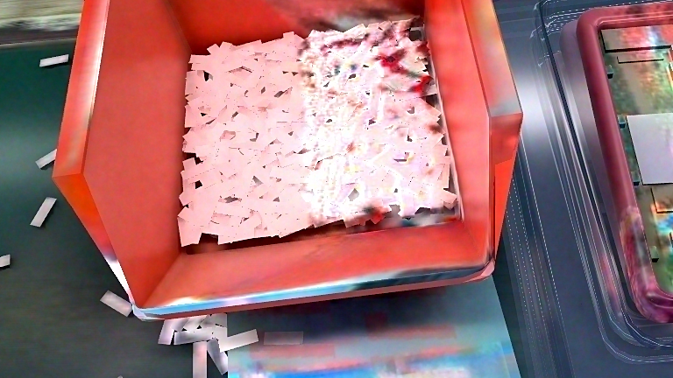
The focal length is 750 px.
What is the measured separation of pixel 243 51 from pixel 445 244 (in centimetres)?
13.4

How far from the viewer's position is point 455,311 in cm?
26.1

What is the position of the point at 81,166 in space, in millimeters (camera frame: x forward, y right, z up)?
(217, -74, 6)

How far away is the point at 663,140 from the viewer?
0.24m

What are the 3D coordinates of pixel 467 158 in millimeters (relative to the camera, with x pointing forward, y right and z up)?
(251, 44, 10)

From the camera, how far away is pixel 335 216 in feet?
0.91

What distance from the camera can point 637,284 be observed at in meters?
0.21

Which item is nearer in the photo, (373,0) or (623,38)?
(623,38)

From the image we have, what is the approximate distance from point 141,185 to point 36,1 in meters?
0.19

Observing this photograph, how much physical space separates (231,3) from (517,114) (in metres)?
0.16

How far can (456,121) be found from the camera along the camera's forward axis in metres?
0.27

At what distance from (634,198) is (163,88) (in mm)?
179

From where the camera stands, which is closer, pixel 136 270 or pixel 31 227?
pixel 136 270

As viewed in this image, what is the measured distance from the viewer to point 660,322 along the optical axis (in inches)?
8.41

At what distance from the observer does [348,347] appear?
259 millimetres

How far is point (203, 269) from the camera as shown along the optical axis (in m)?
0.27

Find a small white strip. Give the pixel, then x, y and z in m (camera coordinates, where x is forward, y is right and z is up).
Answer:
(219, 318), at (0.272, -0.042, -0.047)
